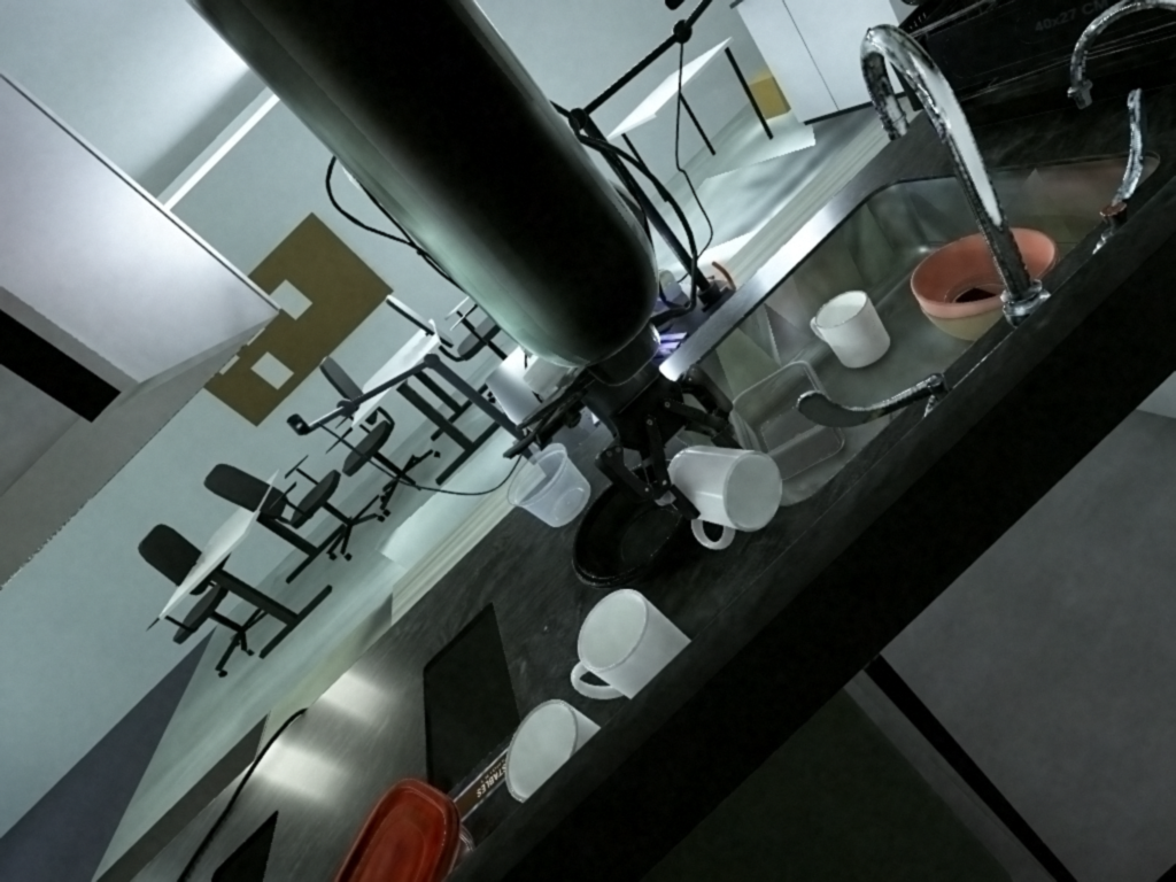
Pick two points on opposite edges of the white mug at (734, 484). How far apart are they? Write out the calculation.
Physical size ≈ 8.2 cm
Edge pixels: (692, 503), (777, 466)
Size in the image = √((777 − 692)² + (503 − 466)²) = 93 px
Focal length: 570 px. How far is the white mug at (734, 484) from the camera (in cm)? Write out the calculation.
Depth = focal length × physical size / size in the image = 570 × 8.2 / 93 = 50.3 cm
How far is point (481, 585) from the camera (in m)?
0.897
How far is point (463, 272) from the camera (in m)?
0.289
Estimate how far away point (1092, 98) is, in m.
0.663
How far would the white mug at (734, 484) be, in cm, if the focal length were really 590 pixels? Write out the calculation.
Depth = focal length × physical size / size in the image = 590 × 8.2 / 93 = 52.0 cm
